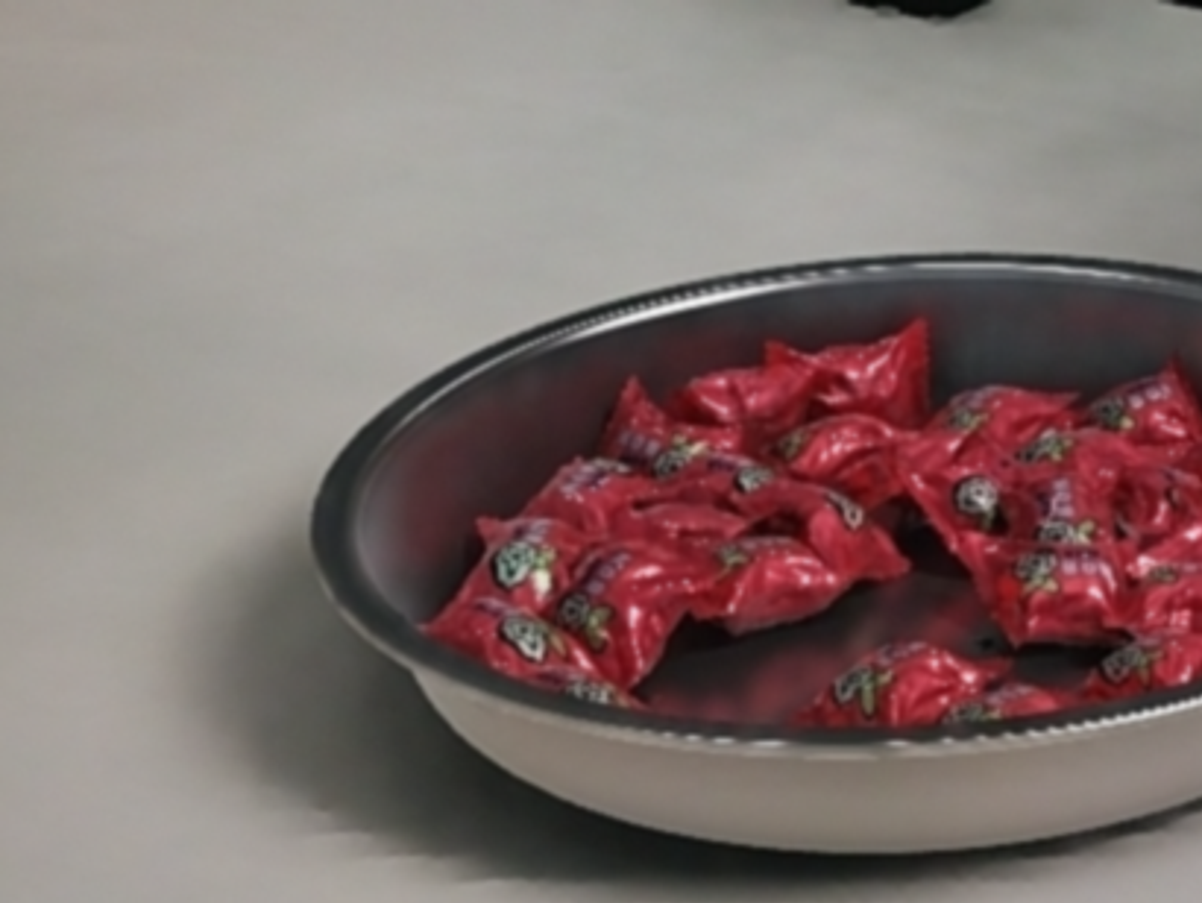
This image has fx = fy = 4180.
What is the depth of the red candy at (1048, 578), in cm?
84.4
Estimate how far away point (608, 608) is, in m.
0.815
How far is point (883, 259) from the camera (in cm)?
91.9
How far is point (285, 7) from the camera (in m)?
1.235
